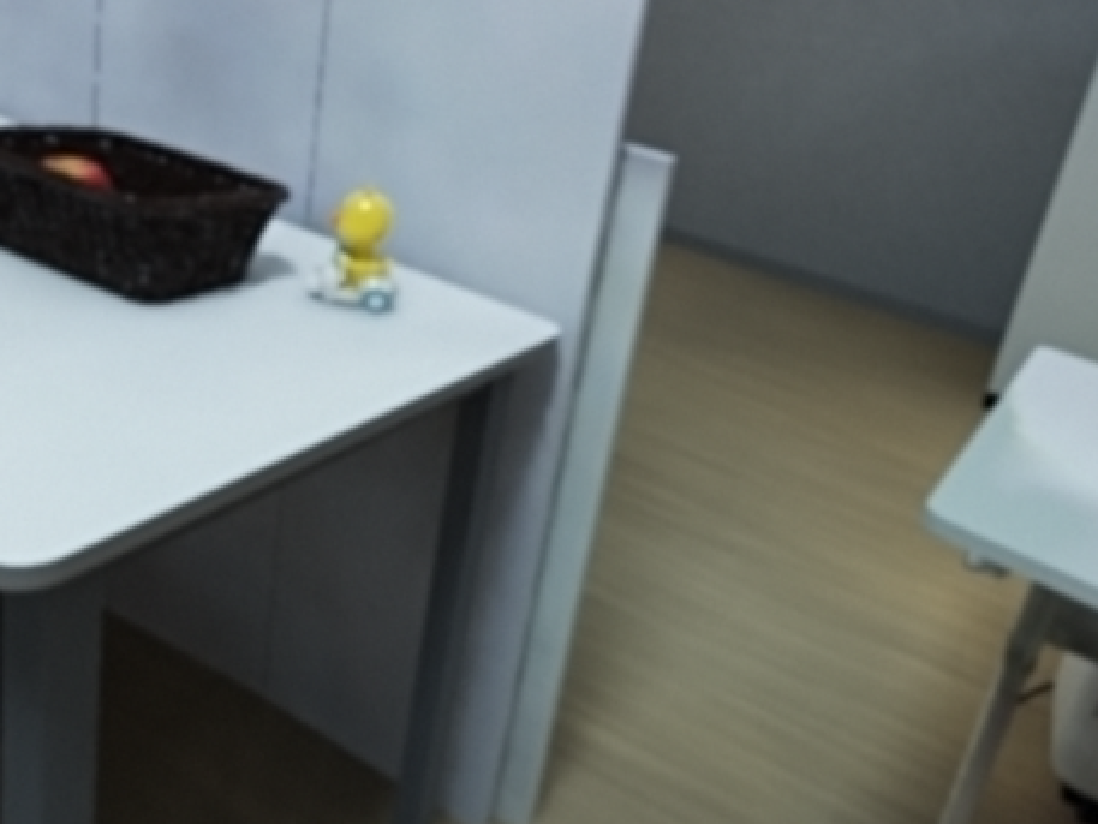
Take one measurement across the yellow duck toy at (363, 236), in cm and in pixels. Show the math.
Actual size: about 11.5 cm
Edge pixels: (348, 302), (373, 194)
Size in pixels = sqrt((373 - 348)^2 + (302 - 194)^2) = 111 px
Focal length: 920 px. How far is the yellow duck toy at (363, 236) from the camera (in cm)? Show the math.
Distance = focal length * actual size / size in pixels = 920 * 11.5 / 111 = 95.3 cm
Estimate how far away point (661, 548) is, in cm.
198.8
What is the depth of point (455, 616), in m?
1.068
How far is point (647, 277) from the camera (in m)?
1.029
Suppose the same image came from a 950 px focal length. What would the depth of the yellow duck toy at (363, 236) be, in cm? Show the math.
Distance = focal length * actual size / size in pixels = 950 * 11.5 / 111 = 98.4 cm
